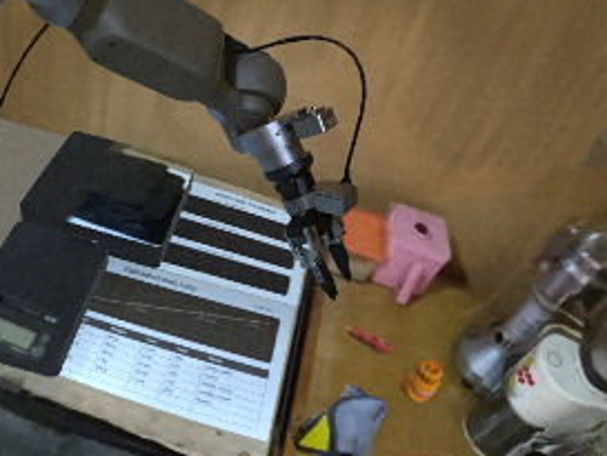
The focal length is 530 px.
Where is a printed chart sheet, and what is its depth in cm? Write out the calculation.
Location: (143, 334)
Endpoints: (83, 318), (279, 374)
Span in pixels = sqrt((279 - 83)^2 + (374 - 318)^2) = 204 px
True span ≈ 26.1 cm
Distance = focal length * true span / span in pixels = 530 * 26.1 / 204 = 67.8 cm
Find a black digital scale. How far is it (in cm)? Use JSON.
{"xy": [41, 319], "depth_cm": 57.2}
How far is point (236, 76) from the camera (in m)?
0.599
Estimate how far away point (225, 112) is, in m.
0.621
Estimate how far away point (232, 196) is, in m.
0.863
